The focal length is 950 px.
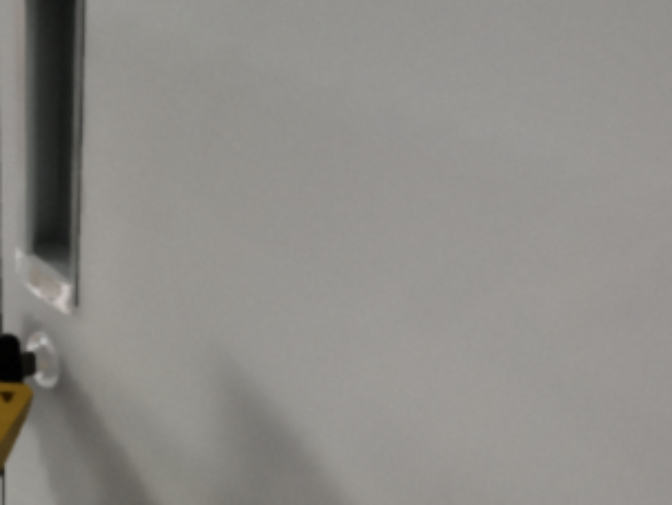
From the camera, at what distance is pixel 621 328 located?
14.7cm

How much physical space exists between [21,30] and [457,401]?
0.177 meters

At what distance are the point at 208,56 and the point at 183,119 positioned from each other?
0.057 ft

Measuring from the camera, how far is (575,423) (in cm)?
15.5

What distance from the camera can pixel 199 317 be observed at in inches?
9.13

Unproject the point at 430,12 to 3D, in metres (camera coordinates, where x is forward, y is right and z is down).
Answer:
(0.167, 0.015, -0.040)

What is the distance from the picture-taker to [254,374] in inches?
8.59

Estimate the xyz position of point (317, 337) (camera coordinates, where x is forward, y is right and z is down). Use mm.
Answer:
(200, -4, 18)

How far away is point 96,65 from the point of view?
25.1 centimetres

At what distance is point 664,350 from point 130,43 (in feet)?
0.499

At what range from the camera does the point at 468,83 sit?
163 mm

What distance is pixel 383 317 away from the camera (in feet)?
0.605

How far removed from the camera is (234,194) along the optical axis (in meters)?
0.214

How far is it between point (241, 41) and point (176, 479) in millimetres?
118

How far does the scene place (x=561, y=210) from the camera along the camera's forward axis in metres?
0.153

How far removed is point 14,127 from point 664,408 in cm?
22.1

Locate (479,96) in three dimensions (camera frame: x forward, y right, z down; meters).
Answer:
(0.162, 0.023, -0.025)
